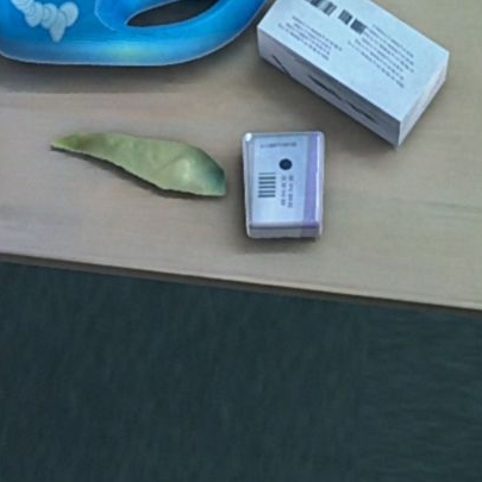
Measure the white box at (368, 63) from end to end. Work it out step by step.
True size: about 13.3 cm
Edge pixels: (275, 1), (428, 103)
Apparent size = sqrt((428 - 275)^2 + (103 - 1)^2) = 184 px
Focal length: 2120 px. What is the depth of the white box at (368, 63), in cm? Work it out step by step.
Depth = focal length * true size / apparent size = 2120 * 13.3 / 184 = 153.2 cm
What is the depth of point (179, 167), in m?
1.544
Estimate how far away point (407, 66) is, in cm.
150.2
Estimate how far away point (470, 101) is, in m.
1.549
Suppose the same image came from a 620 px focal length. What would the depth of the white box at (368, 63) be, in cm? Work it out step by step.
Depth = focal length * true size / apparent size = 620 * 13.3 / 184 = 44.8 cm
